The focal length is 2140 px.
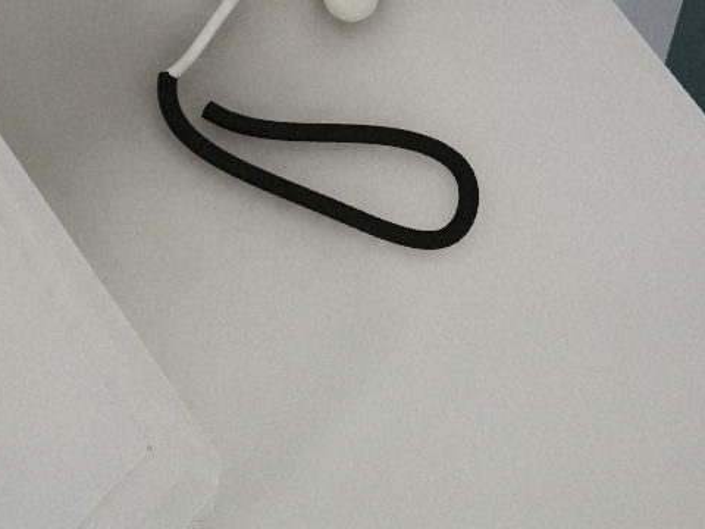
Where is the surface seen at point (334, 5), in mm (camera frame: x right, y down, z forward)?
(-3, -46, 378)

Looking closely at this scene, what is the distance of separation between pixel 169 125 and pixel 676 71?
90.1 centimetres

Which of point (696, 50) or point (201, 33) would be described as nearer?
point (201, 33)

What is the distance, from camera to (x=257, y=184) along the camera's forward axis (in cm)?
36.9

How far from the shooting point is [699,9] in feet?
4.129

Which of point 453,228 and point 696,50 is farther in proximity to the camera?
point 696,50

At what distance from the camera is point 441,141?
374 mm

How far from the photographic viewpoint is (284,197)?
14.52 inches

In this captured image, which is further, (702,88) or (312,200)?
(702,88)

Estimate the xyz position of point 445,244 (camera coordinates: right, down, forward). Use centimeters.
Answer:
(1.6, -0.3, 36.7)

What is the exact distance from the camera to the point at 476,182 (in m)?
0.371

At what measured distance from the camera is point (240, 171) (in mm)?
370

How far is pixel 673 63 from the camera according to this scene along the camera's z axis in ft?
4.081

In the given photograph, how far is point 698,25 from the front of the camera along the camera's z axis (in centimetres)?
125.4

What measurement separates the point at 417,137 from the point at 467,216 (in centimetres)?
1.7

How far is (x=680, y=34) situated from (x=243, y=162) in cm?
91.4

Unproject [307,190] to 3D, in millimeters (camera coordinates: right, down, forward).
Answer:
(-8, -13, 369)

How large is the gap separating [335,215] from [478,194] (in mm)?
25

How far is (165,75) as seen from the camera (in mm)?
376
